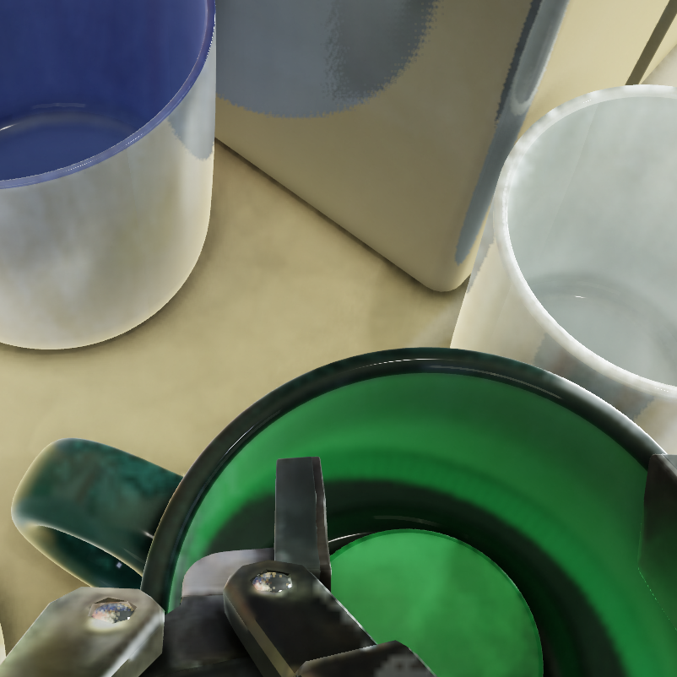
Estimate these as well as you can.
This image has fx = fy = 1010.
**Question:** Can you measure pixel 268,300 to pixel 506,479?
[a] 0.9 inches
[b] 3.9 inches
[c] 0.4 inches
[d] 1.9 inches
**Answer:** b

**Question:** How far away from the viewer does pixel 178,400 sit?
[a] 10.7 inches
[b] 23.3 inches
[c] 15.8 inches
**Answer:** a

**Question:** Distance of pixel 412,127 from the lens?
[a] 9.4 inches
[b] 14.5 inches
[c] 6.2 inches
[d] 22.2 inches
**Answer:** a

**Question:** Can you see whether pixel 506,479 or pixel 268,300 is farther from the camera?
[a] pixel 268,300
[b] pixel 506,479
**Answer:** a

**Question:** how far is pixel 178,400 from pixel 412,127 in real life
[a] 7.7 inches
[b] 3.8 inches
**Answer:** b

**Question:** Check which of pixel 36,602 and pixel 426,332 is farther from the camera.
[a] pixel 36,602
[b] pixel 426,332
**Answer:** b

